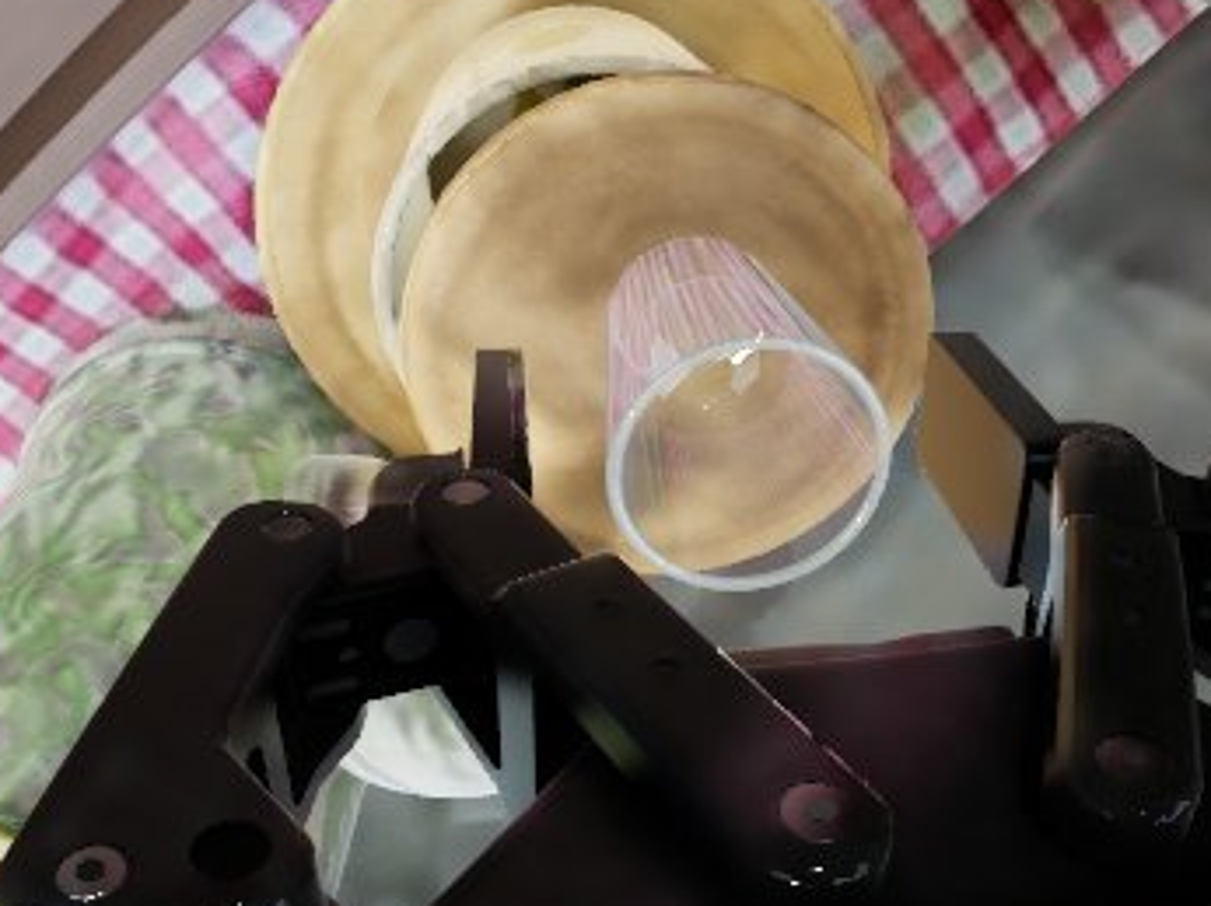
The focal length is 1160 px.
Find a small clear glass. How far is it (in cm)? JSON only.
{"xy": [750, 425], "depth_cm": 18.8}
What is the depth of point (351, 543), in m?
0.121
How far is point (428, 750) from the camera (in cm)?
17.1
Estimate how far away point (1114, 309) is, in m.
0.241
